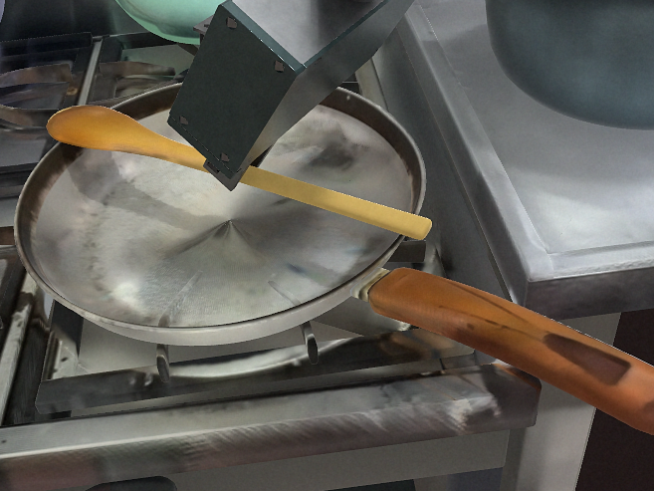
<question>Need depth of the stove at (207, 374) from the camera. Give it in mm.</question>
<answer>Its depth is about 434 mm.</answer>
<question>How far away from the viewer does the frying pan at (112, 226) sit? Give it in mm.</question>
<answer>That's 524 mm.</answer>
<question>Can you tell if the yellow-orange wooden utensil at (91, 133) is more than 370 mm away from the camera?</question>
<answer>Yep.</answer>
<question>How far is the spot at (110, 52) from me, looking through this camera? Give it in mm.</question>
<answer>Maybe 780 mm.</answer>
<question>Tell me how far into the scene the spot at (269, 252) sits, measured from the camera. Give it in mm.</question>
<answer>Its depth is about 496 mm.</answer>
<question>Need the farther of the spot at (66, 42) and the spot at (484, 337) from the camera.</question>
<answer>I'd go with the spot at (66, 42).</answer>
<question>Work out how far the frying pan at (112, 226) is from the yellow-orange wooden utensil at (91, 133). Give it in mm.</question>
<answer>Estimated: 68 mm.</answer>
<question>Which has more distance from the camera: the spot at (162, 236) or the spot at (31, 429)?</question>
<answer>The spot at (162, 236), I'd say.</answer>
